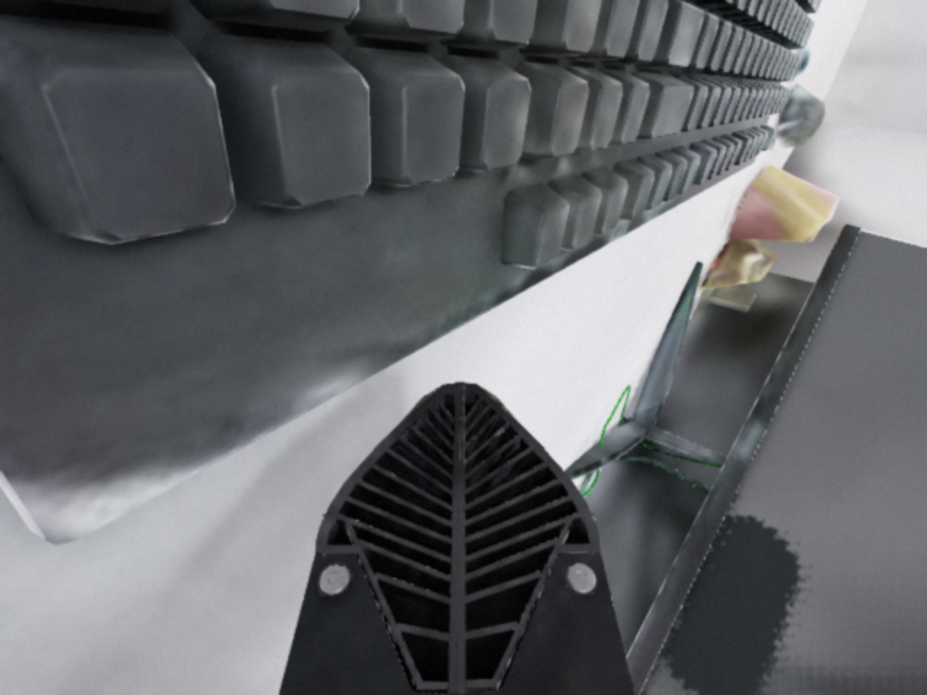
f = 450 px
How far must the fingertips go to be at the spot at [672, 99]?
12.1 cm in a straight line.

Which way is the spot at [905, 663], left or right of the gripper jaws?
That's right.

How far into the scene is the spot at [905, 663], counting from the camera?
Roughly 29.8 cm from the viewpoint.

Would you say the spot at [439, 254] is less than 9 cm from the gripper's fingertips? True or false?
True

